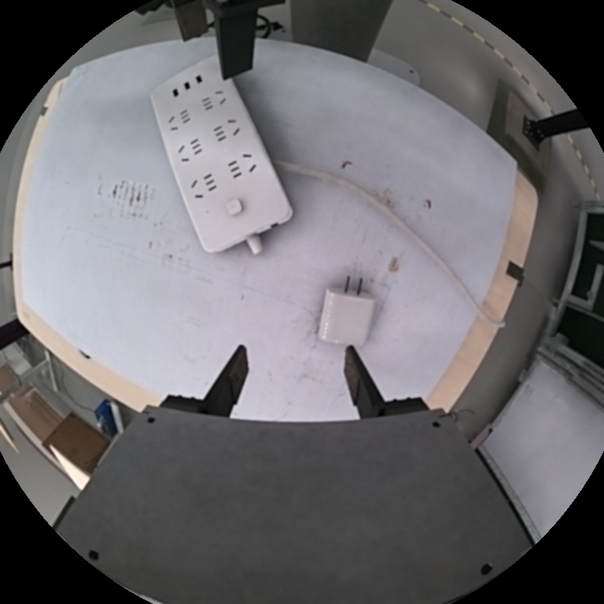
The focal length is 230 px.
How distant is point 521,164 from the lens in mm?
692

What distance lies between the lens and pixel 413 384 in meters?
0.270

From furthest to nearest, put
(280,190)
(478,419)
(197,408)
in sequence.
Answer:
(478,419) > (280,190) > (197,408)

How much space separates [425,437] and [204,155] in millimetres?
252

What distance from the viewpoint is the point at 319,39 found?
0.197 m

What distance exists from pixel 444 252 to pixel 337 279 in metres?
0.128

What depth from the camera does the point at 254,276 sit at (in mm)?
231

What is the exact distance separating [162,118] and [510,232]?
0.455 m

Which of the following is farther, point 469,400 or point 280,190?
point 469,400

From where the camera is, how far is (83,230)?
8.25 inches

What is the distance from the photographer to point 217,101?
151 mm

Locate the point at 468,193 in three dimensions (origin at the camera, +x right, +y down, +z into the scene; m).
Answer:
(0.193, -0.126, 0.200)

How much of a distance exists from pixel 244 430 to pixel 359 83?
0.315 metres

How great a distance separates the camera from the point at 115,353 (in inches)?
10.31

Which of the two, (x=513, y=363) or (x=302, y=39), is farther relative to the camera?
(x=513, y=363)

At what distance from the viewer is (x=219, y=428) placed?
8.3 centimetres

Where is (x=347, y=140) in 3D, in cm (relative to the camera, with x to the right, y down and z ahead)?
(4.5, -16.2, 19.0)
